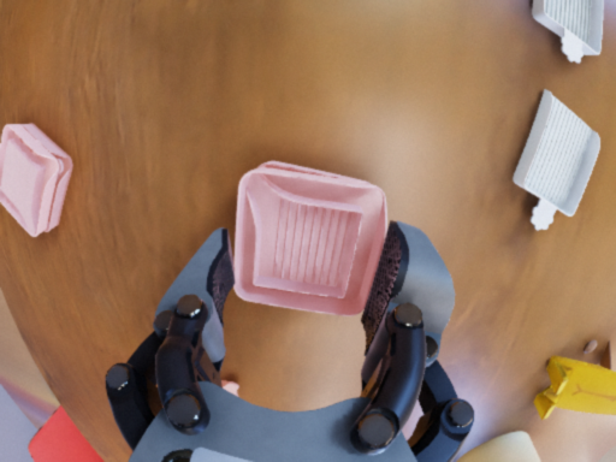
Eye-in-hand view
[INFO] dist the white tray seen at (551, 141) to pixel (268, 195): 162 millimetres
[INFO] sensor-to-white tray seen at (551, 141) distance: 130 millimetres
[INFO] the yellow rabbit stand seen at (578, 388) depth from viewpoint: 175 millimetres
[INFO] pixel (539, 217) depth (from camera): 136 millimetres
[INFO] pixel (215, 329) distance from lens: 91 millimetres
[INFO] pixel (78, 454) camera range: 496 millimetres
